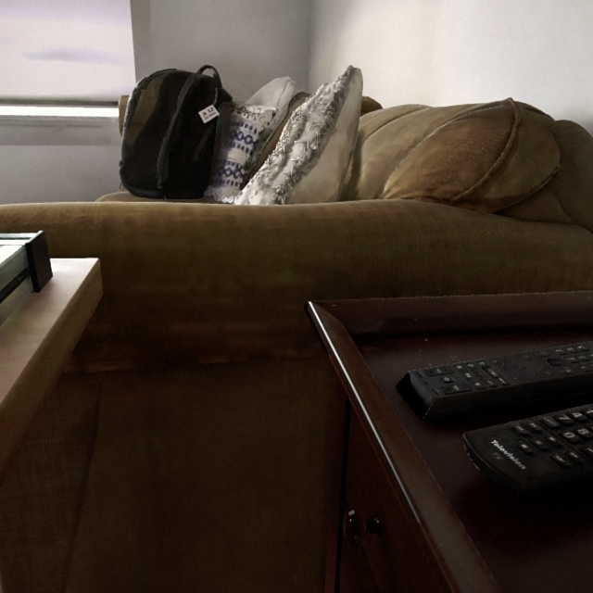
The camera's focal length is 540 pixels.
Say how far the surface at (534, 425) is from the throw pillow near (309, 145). It comes to 641 mm.
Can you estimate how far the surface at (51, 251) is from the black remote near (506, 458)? Straight line: 519 mm.
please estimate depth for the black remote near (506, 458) I'd say 285 mm.
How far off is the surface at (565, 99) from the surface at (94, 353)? Estimated: 852 mm.
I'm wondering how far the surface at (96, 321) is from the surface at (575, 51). Straight line: 858 mm.
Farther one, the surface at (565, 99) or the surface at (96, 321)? The farther one is the surface at (565, 99).
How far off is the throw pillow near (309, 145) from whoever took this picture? I'd estimate 857 mm.
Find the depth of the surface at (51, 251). Maybe 605 mm.
